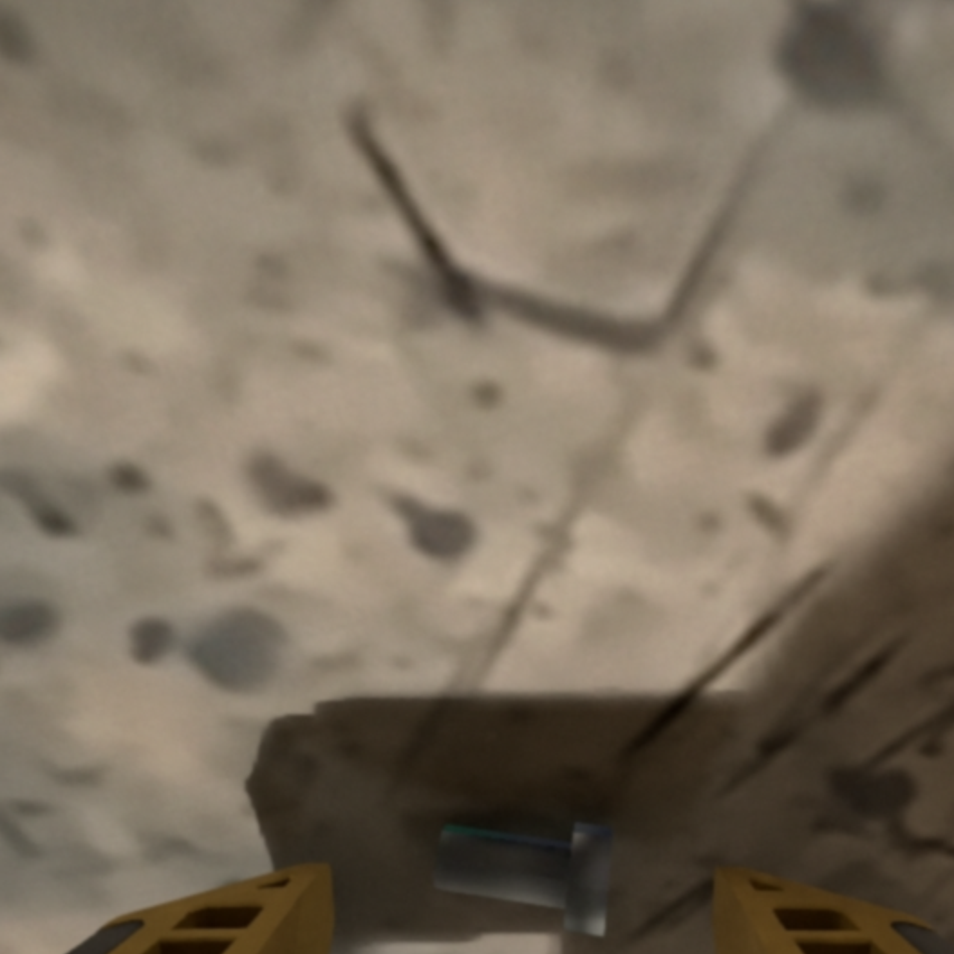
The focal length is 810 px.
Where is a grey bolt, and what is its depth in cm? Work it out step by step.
Location: (461, 869)
Edges: (435, 857), (608, 882)
Apparent size = √((608 - 435)² + (882 - 857)²) = 175 px
Actual size ≈ 3.1 cm
Distance = focal length × actual size / apparent size = 810 × 3.1 / 175 = 14.3 cm
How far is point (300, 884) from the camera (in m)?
0.13
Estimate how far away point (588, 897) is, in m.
0.14
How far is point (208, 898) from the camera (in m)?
0.13
